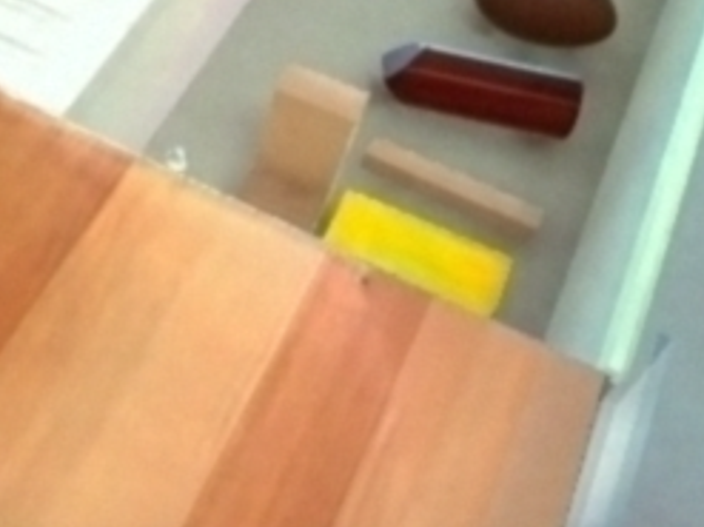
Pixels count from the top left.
Roughly how far is the dark brown egg seen at <540, 9> from pixel <61, 155> in the actual scene in cm? Roughly is fine.
=> 25cm
At what distance from the camera does the thin light wooden stick seen at <508, 217> appear in cm? Roughly is fine.
=> 47cm
Would pixel <654, 220> be farther from the viewpoint than pixel <682, 18>?
=> no
Quick sanity check: the dark brown egg seen at <540, 9> more than 30cm out from the camera?
=> yes
